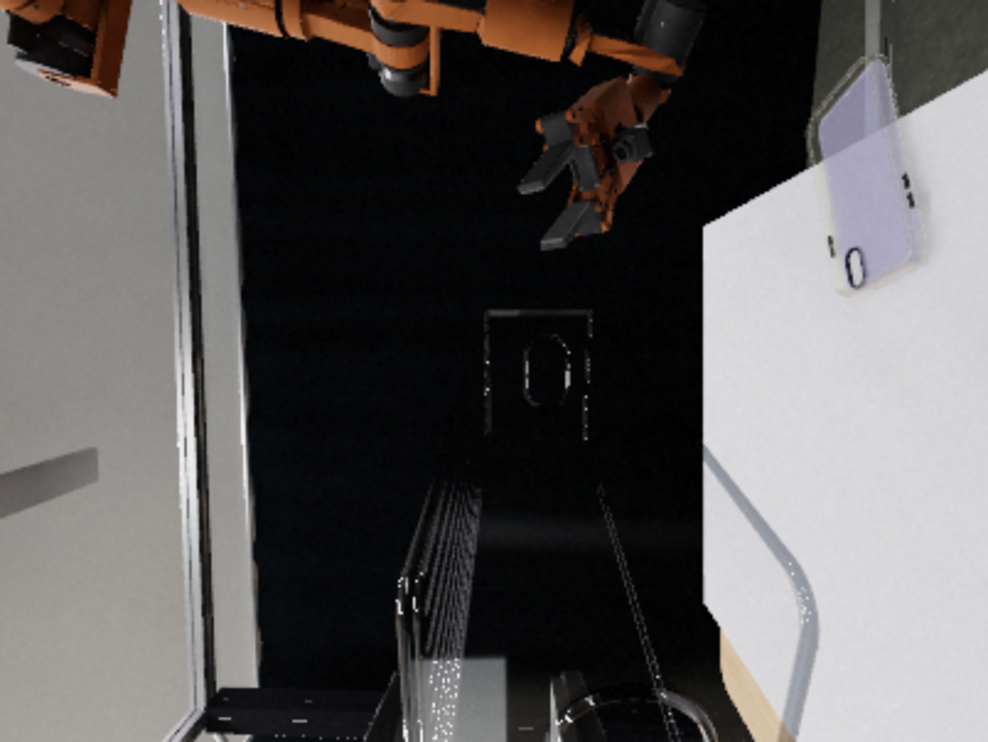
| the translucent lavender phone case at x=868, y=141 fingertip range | 39.6 cm |
